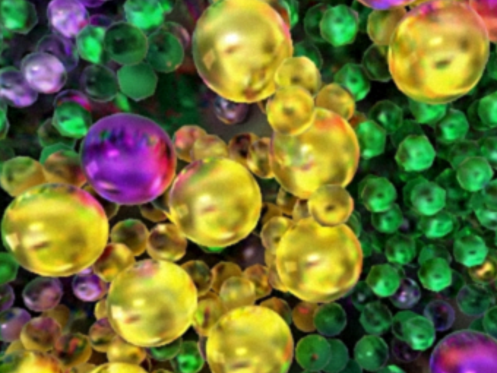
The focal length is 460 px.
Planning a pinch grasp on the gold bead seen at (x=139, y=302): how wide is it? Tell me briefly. About 0.029 m.
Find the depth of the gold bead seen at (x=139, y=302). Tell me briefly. Looks like 0.143 m.
